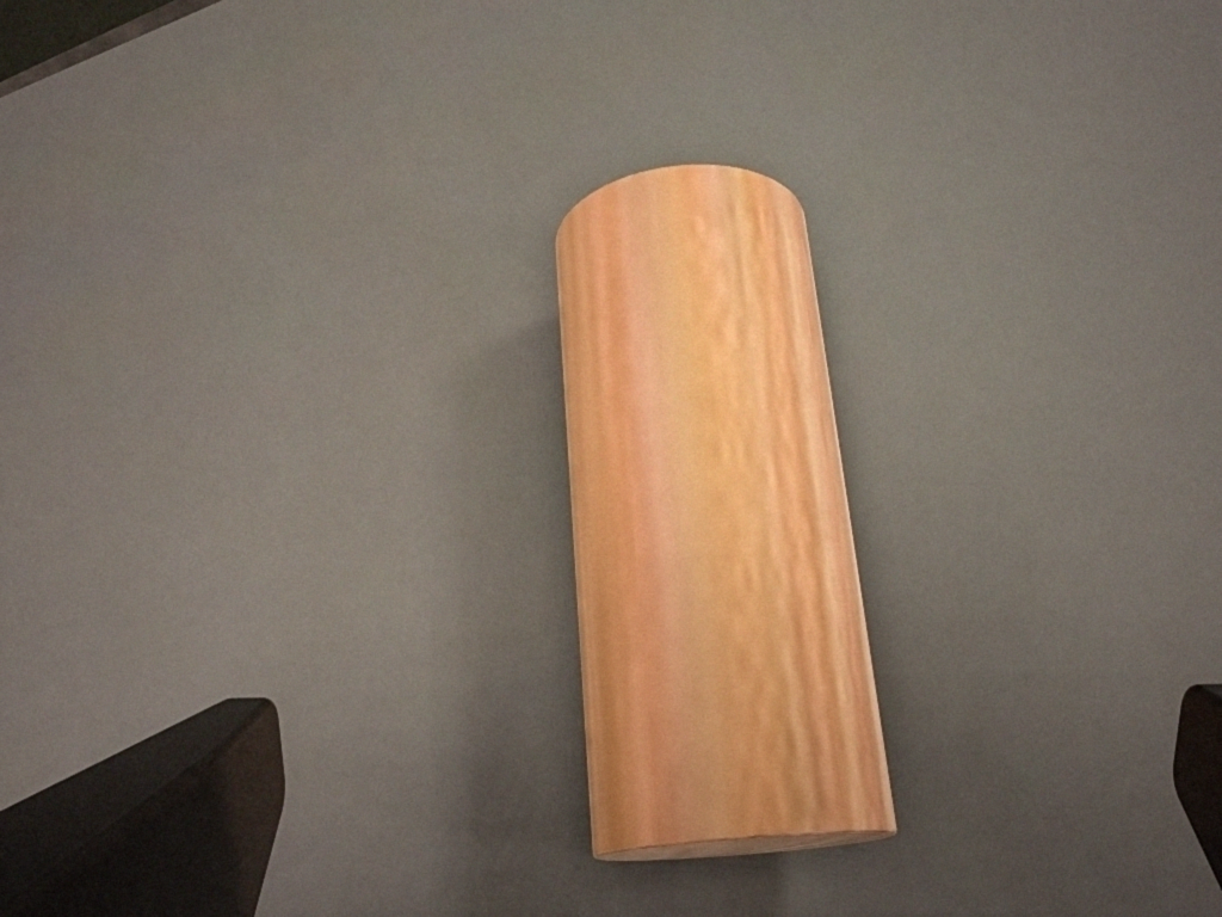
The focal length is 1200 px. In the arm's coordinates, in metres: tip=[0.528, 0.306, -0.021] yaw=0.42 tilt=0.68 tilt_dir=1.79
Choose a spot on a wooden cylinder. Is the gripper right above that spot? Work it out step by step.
Wooden cylinder: pixel (767, 727)
Where the gripper would land: (624, 812)
Gap right in the image ~ 0.017 m
Gap up in the image ~ 0.010 m
Image right, in the arm's axes = (cos(yaw), sin(yaw)) = (cos(0.42), sin(0.42)) = (0.913, 0.408)
Image up, in the arm's axes = (-sin(yaw), cos(yaw)) = (-0.408, 0.913)
Move = gap right * image right + gap up * image up = 0.017 * (0.913, 0.408) + 0.010 * (-0.408, 0.913) = (0.011, 0.016) m
New position = tip + move = (0.528, 0.306) + (0.011, 0.016) = (0.539, 0.322) m
Length of the move = sqrt(0.011**2 + 0.016**2) = 0.019 m
Lined up (within 0.02 m)? 0.019 < 0.02, so yes
